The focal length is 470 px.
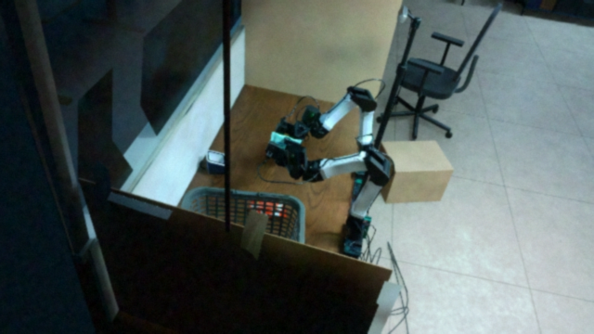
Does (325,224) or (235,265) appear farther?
(325,224)

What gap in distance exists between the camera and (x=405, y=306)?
103.80 inches

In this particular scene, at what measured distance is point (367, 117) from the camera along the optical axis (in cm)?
210.5

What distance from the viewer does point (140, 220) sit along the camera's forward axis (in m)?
1.25

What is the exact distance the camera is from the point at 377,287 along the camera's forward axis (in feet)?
3.71

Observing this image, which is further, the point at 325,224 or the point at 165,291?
the point at 325,224

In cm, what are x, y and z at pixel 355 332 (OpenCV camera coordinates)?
(15.8, 45.2, 127.6)

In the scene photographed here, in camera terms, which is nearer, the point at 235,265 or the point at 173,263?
the point at 235,265

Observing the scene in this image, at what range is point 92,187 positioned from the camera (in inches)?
47.73

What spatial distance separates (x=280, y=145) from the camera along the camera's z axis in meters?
1.92

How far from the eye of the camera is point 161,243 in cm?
129.0

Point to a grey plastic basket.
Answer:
(244, 196)

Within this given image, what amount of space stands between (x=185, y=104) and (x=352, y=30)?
3.389ft

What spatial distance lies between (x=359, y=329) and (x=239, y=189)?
103.7 cm

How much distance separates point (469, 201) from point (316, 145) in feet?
4.91

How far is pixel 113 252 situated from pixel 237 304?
401mm

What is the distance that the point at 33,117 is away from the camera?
103.2cm

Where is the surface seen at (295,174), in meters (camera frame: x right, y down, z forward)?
(-0.005, 0.030, 1.775)
